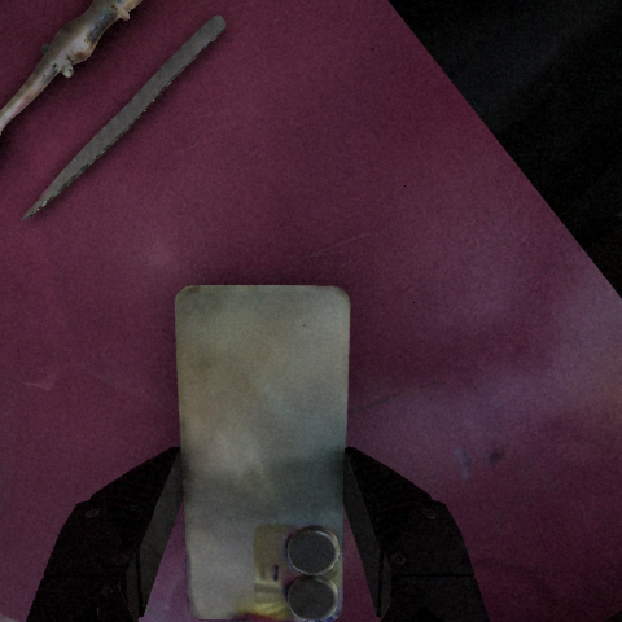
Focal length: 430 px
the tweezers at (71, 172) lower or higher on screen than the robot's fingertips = higher
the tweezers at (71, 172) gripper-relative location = 0.093 m to the left / 0.139 m up / 0.025 m forward
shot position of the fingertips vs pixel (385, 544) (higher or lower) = higher
